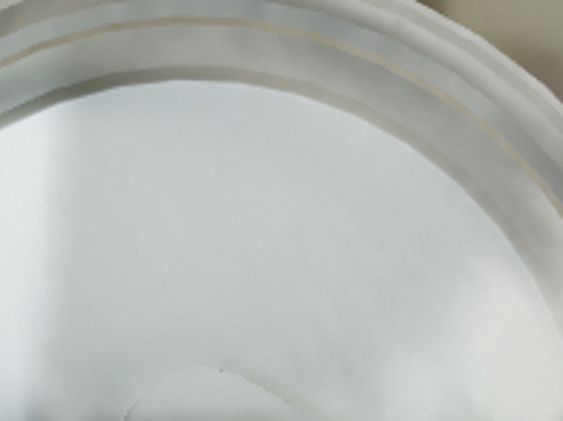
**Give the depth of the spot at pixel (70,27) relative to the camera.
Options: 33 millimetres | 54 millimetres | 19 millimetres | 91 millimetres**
91 millimetres

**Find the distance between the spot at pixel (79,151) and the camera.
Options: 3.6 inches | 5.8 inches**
3.6 inches

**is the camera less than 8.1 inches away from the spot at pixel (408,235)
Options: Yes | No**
Yes

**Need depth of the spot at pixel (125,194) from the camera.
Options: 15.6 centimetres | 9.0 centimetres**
9.0 centimetres

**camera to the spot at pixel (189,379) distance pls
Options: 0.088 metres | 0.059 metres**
0.088 metres

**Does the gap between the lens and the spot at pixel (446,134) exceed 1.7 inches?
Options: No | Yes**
Yes

